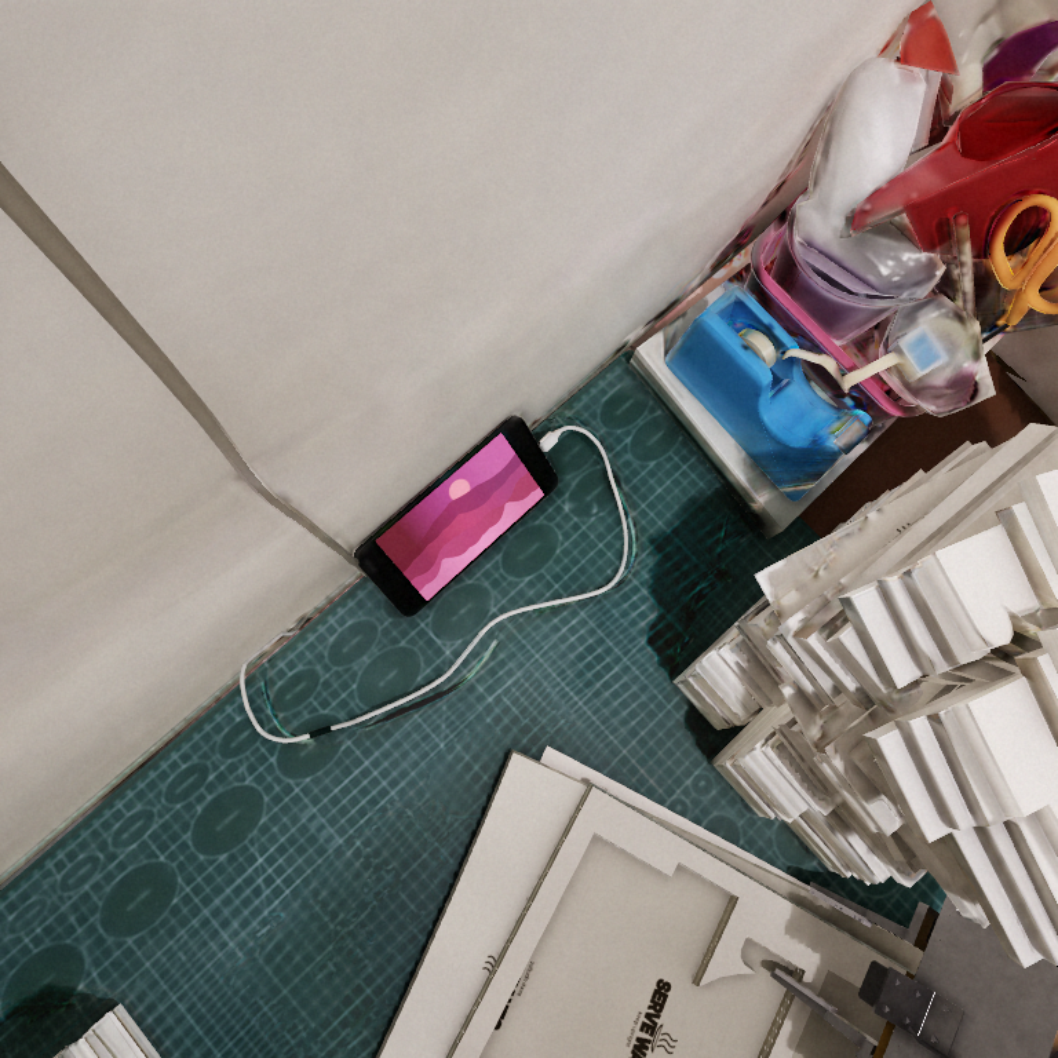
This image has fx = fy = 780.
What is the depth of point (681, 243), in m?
0.575
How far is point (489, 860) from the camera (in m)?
0.564
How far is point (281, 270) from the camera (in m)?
0.253
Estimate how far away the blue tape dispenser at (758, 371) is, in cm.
57.3
